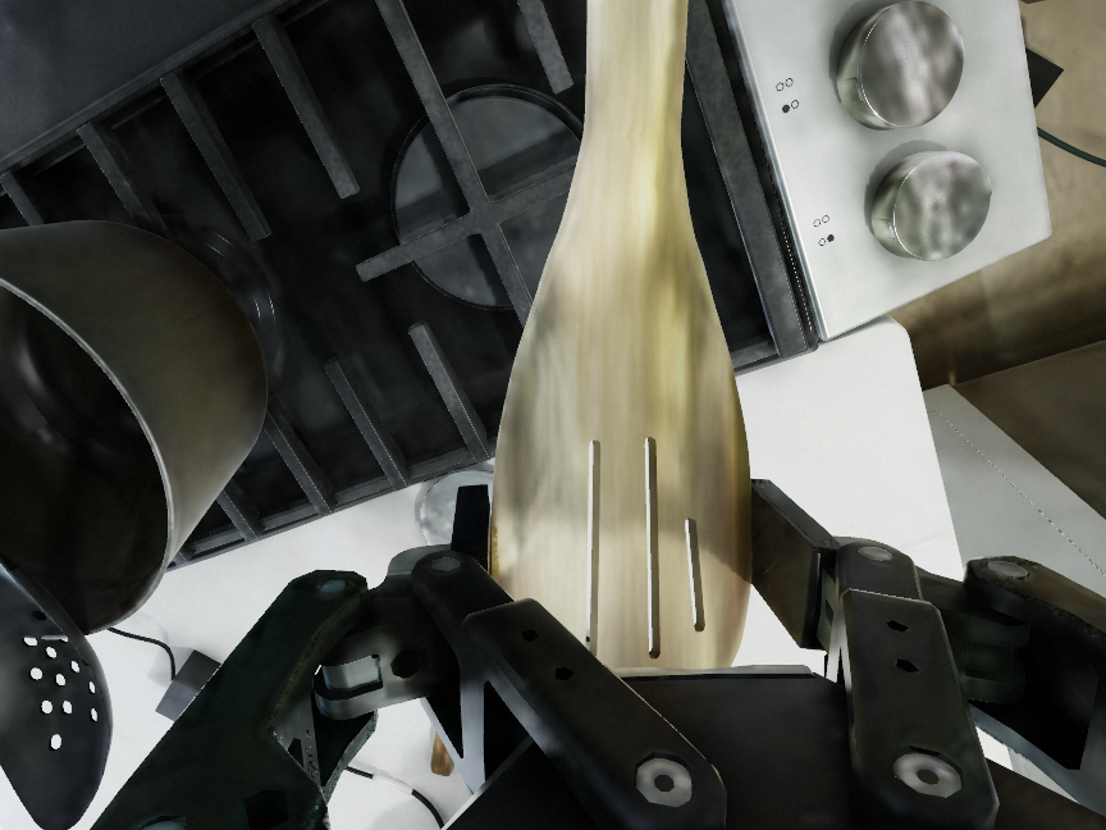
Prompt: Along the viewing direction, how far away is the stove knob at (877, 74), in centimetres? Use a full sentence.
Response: Measured from the camera, the stove knob at (877, 74) is 31.2 cm away.

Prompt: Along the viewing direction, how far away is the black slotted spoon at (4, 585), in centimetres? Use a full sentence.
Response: Measured from the camera, the black slotted spoon at (4, 585) is 30.9 cm away.

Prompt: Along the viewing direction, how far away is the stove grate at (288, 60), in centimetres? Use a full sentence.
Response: Measured from the camera, the stove grate at (288, 60) is 32.9 cm away.

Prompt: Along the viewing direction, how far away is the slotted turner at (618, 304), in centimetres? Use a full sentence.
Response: Measured from the camera, the slotted turner at (618, 304) is 14.1 cm away.

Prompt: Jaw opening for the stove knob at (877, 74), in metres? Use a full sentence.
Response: The real width of the stove knob at (877, 74) is roughly 0.057 m.

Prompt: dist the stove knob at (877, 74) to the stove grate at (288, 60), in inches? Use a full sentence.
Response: The stove knob at (877, 74) and the stove grate at (288, 60) sit about 10.9 in from each other.

